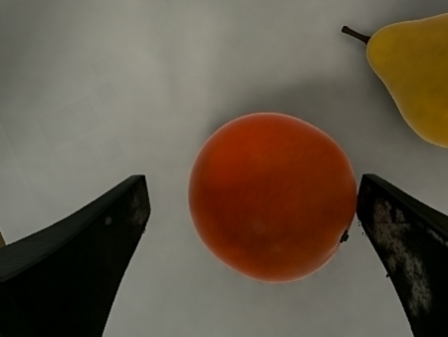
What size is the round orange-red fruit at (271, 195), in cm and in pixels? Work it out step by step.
Actual size: about 6.6 cm
Edge pixels: (206, 142), (337, 249)
Size in the image = sqrt((337 - 206)^2 + (249 - 142)^2) = 169 px
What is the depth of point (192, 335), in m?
0.155
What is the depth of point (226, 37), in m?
0.169
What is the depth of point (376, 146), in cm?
16.6
